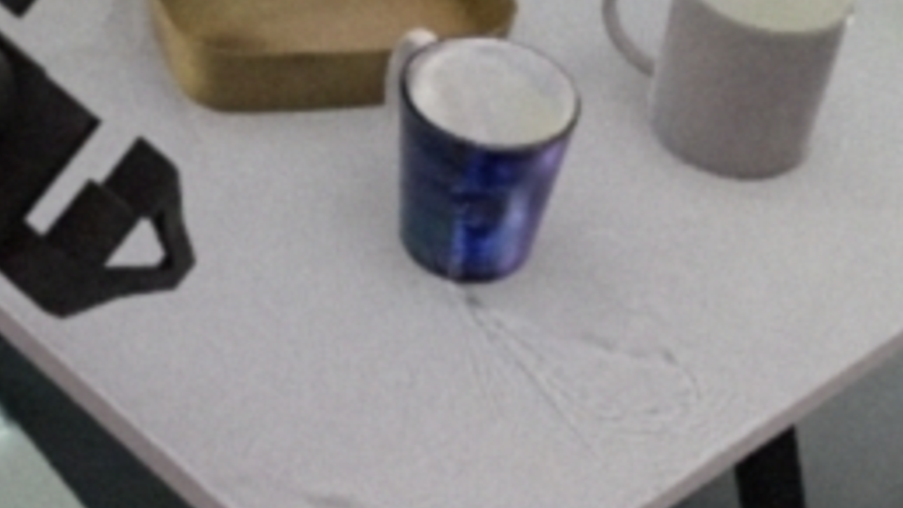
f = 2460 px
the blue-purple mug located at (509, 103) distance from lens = 1.102 meters
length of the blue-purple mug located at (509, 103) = 0.109 meters
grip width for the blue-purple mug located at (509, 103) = 0.069 meters
